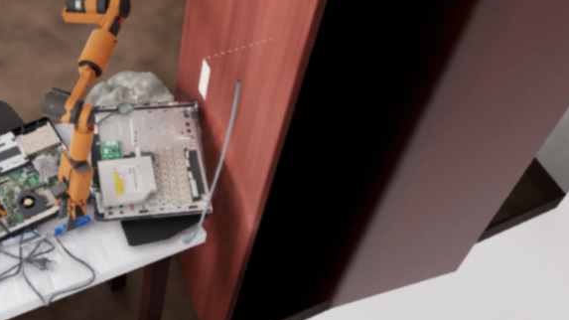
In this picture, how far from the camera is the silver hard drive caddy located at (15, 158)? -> 2.12 meters
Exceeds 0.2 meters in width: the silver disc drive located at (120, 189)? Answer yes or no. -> no
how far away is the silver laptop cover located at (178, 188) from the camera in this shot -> 2.08 meters
